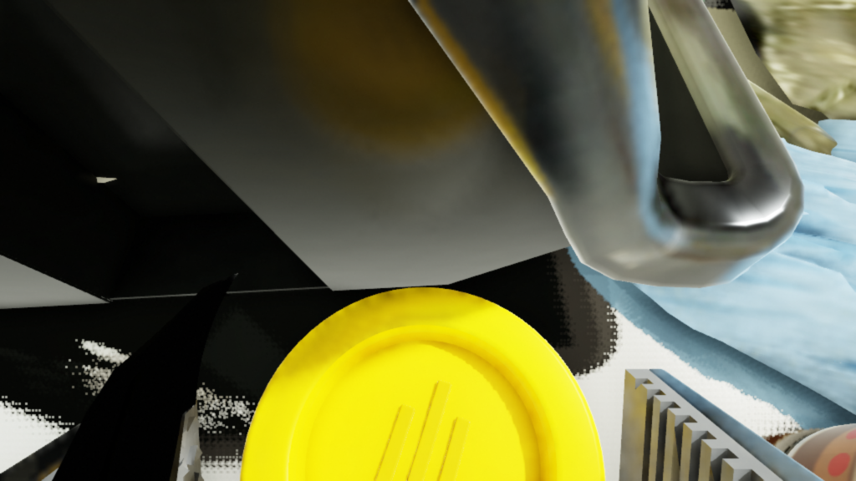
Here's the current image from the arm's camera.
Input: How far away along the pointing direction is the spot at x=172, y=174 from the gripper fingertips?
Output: 54 mm.
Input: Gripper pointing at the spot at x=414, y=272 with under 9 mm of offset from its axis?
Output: No.
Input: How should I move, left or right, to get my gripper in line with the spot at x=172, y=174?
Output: Left.
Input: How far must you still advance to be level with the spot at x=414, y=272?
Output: 51 mm.
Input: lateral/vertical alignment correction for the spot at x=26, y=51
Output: Left by 73 mm, then up by 69 mm.
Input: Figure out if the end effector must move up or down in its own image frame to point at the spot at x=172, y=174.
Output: Up.
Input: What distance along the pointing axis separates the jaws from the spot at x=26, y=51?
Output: 12 mm.
